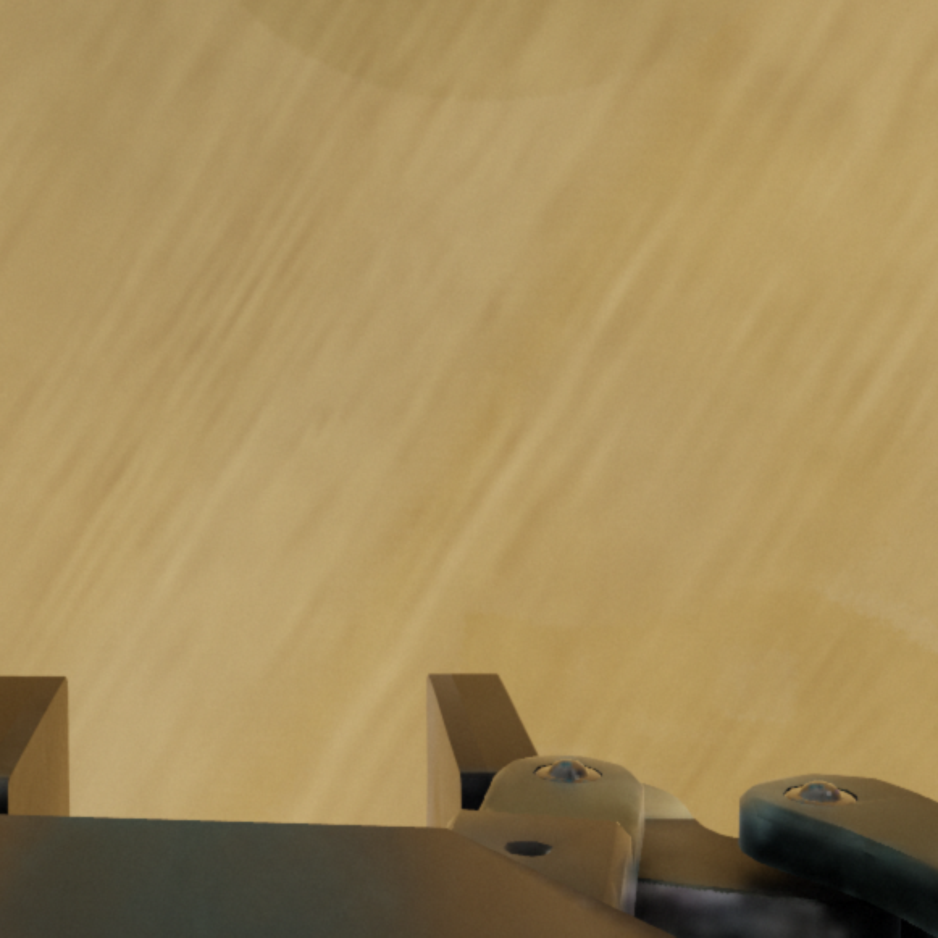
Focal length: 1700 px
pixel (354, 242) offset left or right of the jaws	0.015 metres to the right
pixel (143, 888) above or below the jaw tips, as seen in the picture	below
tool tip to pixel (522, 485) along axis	0.100 metres
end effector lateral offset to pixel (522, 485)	0.042 metres to the right
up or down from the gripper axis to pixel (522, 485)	up
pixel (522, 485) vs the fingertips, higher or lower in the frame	higher
